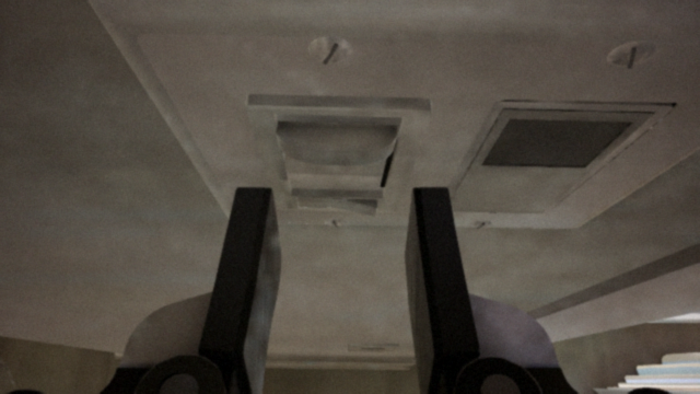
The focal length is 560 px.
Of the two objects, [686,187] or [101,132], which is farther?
[686,187]

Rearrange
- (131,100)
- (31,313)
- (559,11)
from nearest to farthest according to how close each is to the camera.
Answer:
(559,11) < (131,100) < (31,313)

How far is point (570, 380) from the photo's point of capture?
4.108 ft

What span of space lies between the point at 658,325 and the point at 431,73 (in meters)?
1.422

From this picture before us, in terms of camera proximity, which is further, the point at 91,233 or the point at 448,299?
the point at 91,233

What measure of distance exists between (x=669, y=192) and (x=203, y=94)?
136mm

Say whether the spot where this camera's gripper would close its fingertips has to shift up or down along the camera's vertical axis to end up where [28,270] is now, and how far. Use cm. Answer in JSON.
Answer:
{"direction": "down", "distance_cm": 3.3}

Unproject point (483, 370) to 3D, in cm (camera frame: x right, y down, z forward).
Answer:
(1.8, 2.4, 7.7)

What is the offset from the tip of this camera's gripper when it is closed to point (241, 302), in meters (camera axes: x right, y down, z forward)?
(-0.016, 0.011, -0.029)

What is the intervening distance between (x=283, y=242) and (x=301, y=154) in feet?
0.389

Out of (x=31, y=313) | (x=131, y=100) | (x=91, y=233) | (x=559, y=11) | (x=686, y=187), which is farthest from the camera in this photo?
(x=31, y=313)

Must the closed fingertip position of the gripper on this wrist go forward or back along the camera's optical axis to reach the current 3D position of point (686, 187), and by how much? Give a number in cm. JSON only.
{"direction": "forward", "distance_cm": 4.4}

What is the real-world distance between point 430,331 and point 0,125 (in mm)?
105

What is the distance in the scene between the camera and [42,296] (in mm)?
371

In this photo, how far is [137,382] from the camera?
0.266 ft

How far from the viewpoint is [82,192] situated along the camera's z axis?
169mm

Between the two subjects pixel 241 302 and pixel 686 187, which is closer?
pixel 241 302

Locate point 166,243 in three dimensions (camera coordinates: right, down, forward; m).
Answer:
(-0.075, 0.019, 0.229)

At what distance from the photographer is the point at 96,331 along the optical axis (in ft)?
2.015

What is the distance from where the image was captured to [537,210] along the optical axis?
15.9cm

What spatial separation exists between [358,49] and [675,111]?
0.062 m

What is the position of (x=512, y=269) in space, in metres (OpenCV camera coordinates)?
(0.079, 0.036, 0.275)

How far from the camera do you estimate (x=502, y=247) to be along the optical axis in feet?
0.760

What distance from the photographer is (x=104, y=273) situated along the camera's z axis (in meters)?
0.292

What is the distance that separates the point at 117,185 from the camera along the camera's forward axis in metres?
0.163

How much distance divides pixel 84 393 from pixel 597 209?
132.7 centimetres

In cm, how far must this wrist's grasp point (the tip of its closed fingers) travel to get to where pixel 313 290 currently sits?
23.0
